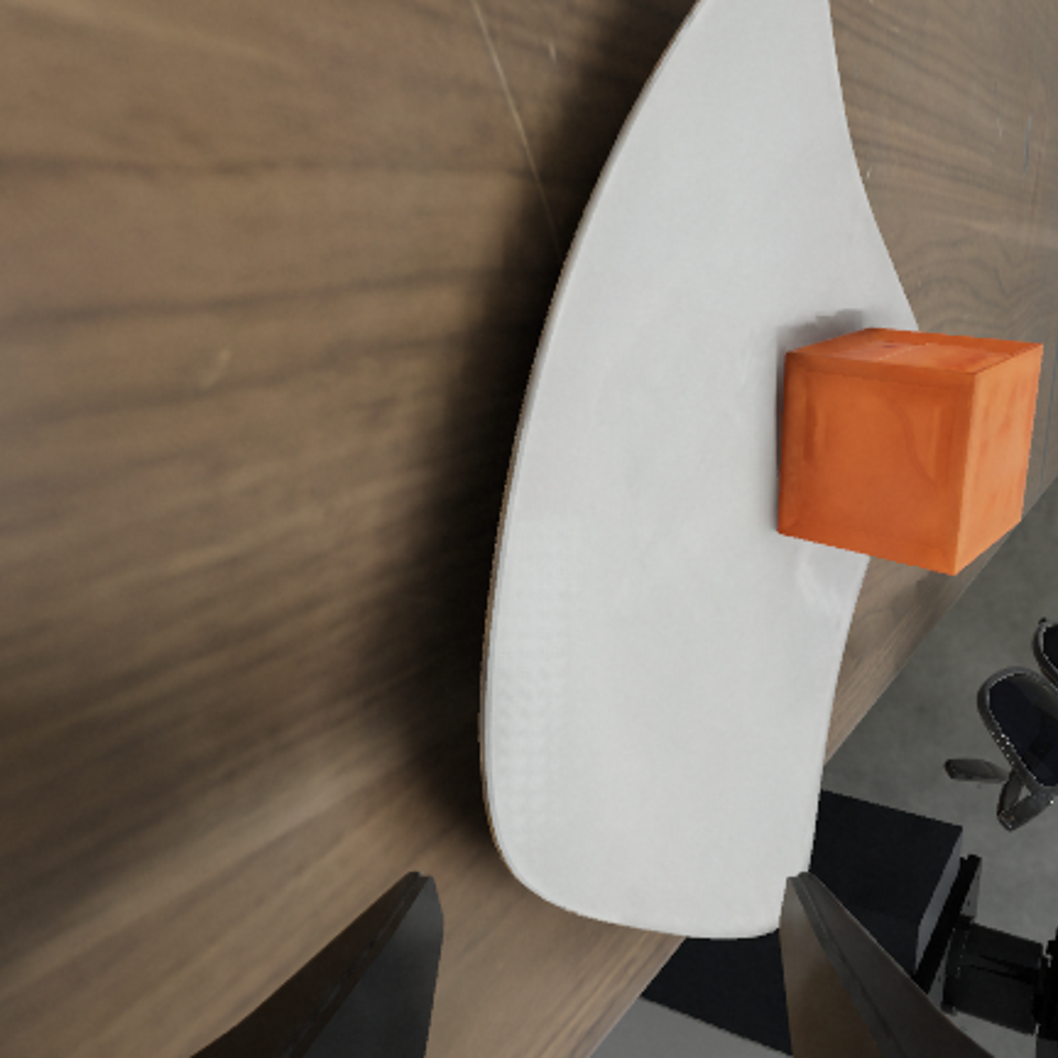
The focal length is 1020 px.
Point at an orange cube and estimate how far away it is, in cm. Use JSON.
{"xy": [951, 461], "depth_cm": 26.4}
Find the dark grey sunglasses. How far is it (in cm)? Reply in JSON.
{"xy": [1042, 755], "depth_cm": 35.8}
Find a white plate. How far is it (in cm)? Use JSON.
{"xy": [664, 420], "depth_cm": 23.0}
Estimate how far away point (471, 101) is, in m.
0.165
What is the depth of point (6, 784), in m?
0.113
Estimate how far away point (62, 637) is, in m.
0.116
